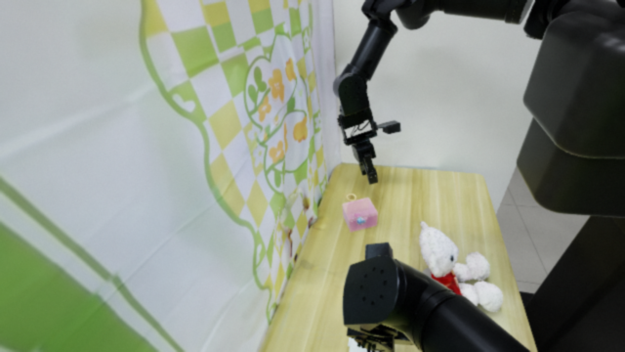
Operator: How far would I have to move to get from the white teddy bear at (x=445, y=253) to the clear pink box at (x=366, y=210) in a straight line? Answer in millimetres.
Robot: 316
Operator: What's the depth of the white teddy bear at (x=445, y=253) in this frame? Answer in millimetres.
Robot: 579
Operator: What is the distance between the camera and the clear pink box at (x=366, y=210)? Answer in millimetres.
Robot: 869
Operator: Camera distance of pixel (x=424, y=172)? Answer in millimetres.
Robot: 1082
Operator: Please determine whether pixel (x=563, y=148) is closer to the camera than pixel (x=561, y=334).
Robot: yep
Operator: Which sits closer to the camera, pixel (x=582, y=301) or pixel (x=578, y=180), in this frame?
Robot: pixel (x=578, y=180)
